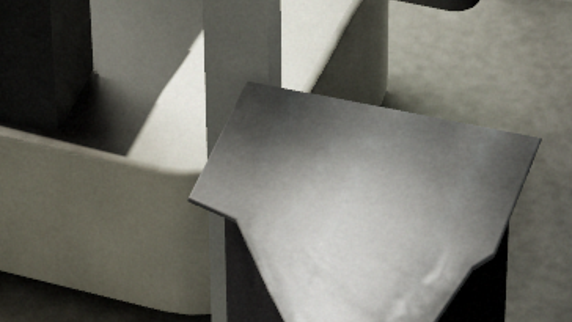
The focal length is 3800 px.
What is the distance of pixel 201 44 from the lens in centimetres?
514.9

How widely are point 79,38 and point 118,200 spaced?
0.220 m

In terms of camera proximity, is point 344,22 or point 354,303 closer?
point 354,303

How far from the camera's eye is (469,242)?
4271 mm

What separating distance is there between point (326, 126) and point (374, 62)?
0.941 meters

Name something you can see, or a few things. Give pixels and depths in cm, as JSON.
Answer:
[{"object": "irregular flat sheet", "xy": [384, 212], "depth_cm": 431.0}]

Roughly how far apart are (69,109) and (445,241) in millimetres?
911

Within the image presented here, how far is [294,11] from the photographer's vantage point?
17.060 feet

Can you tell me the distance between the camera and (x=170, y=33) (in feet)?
16.952

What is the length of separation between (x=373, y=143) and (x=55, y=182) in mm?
757

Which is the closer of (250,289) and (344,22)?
(250,289)

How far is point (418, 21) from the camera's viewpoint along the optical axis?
5.659 m

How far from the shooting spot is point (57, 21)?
16.111 ft

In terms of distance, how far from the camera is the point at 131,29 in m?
5.175

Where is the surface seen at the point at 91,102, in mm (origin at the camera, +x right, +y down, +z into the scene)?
(-258, -77, 5057)

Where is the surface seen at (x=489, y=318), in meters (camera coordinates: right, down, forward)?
(0.240, 0.185, 4.478)

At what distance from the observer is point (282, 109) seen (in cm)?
445.0

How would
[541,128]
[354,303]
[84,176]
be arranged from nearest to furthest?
[354,303] → [84,176] → [541,128]
